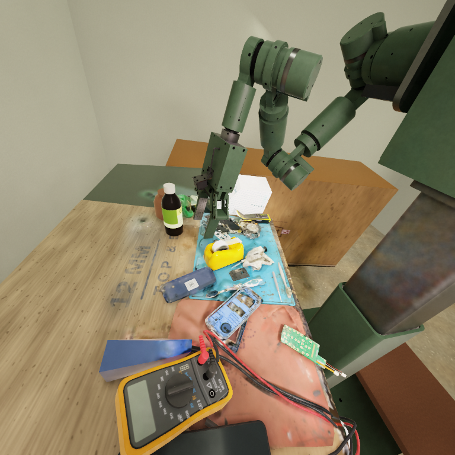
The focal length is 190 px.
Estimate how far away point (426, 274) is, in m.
0.336
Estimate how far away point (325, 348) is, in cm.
56.4
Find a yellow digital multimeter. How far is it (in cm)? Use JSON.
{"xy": [169, 388], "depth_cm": 24.9}
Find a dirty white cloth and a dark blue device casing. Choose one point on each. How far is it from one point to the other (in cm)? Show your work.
Dirty white cloth: pixel (257, 256), depth ≈ 54.0 cm
Dark blue device casing: pixel (204, 279), depth ≈ 46.3 cm
Difference in the image plane ≈ 14.6 cm
Depth difference = 54.0 - 46.3 = 7.7 cm
Straight-line distance = sqrt(difference in the image plane^2 + depth difference^2) = sqrt(14.6^2 + 7.7^2) = 16.5 cm
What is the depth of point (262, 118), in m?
0.413
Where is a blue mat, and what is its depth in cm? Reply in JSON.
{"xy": [269, 291], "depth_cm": 47.1}
